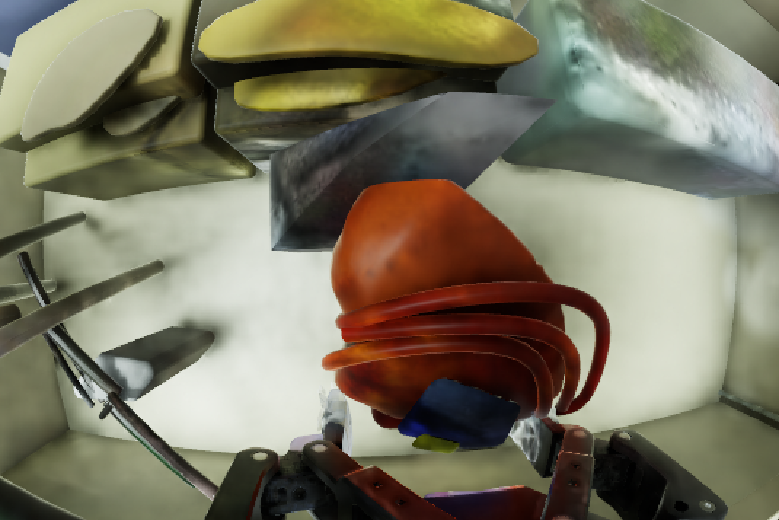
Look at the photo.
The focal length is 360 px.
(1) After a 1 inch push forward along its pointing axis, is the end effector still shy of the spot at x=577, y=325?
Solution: Yes.
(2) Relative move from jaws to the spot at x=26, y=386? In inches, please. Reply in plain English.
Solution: Should be 12.0 inches to the left, 0.8 inches down and 0.8 inches forward.
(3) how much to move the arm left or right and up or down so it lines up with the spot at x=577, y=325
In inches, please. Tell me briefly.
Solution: 4.8 inches to the right and 1.0 inches up, roughly.
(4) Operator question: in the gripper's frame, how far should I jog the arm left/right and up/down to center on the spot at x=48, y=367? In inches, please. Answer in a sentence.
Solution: The sideways and vertical offset from the gripper's axis to the spot at x=48, y=367 is 12.0 inches to the left and 0.5 inches down.
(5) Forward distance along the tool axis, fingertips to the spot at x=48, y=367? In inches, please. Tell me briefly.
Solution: 2.0 inches along the approach axis.
